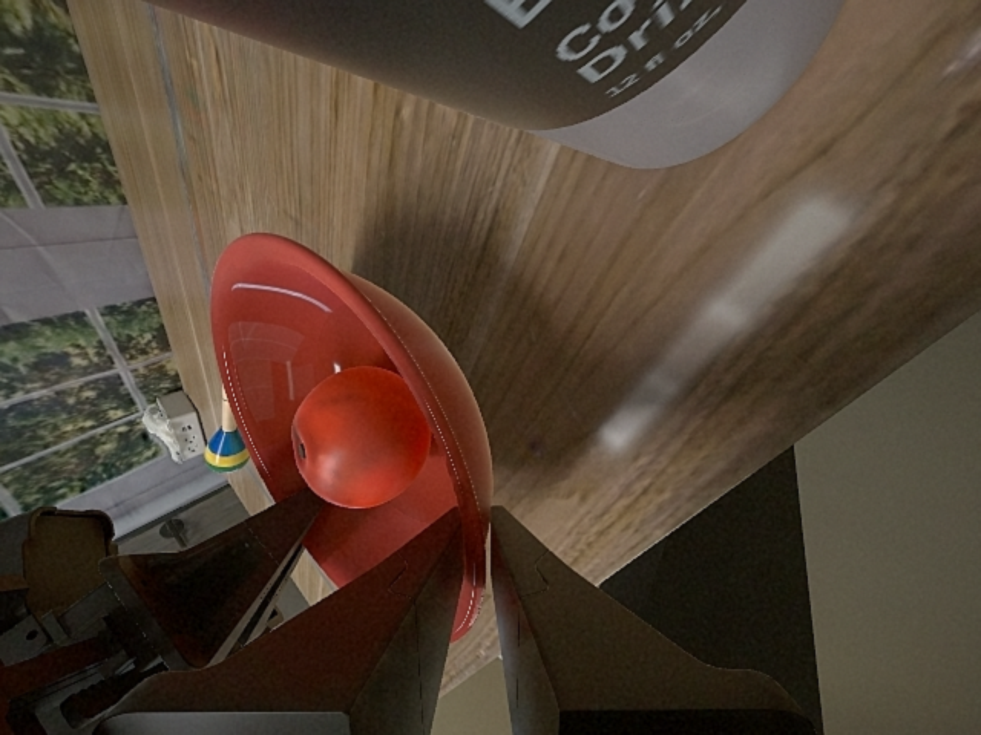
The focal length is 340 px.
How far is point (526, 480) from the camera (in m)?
0.173
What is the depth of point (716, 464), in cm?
11.5
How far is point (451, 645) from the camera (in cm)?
29.9
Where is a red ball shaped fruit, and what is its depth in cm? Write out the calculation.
Pixel: (351, 412)
Edge pixels: (328, 376), (390, 500)
Span in pixels = √((390 - 328)² + (500 - 376)²) = 139 px
Physical span ≈ 5.4 cm
Distance = focal length × physical span / span in pixels = 340 × 5.4 / 139 = 13.2 cm
